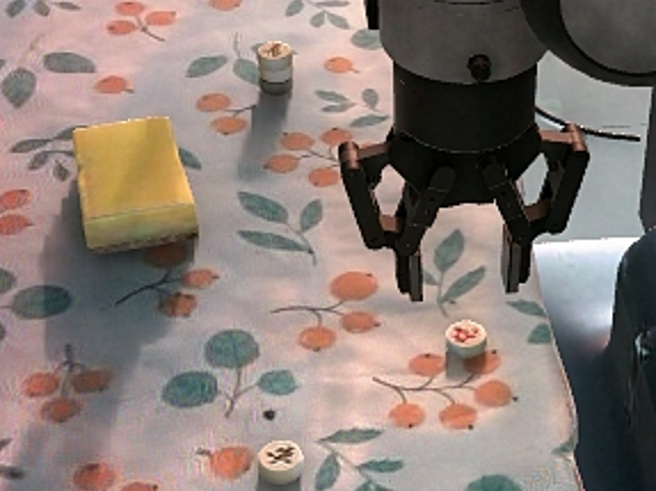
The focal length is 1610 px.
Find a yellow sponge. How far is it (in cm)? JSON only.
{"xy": [145, 202], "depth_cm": 100.4}
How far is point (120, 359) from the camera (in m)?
0.941
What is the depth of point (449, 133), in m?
0.820
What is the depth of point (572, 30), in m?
0.667
